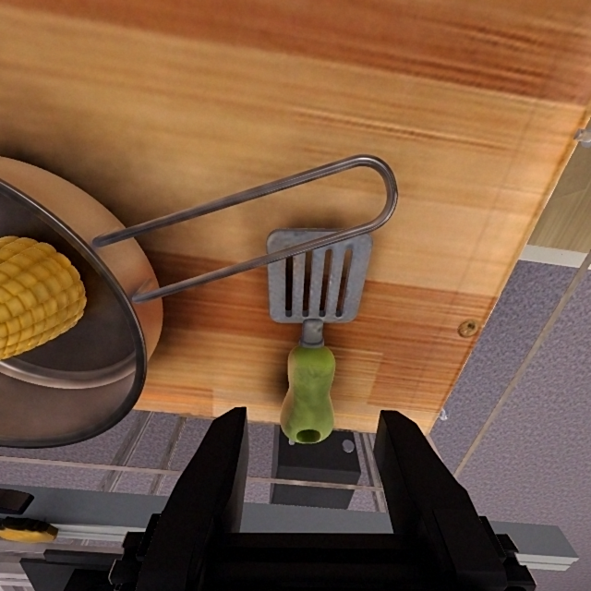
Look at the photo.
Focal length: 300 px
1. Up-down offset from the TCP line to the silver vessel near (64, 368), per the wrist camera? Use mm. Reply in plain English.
It's 12 mm up.
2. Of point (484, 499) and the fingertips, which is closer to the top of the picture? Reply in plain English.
The fingertips are closer to the top edge than point (484, 499).
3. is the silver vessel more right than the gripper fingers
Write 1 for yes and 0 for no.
0
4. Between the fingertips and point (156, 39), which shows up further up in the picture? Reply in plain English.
In the picture, point (156, 39) appears further up.
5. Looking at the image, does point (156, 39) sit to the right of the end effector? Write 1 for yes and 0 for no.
0
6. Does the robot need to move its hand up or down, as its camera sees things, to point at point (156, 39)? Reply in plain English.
I'd say up.
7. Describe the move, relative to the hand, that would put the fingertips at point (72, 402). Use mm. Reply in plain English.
Estimate: 94 mm left, 5 mm up and 7 mm forward.
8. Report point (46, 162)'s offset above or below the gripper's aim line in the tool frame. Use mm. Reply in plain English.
Approximately 91 mm up.
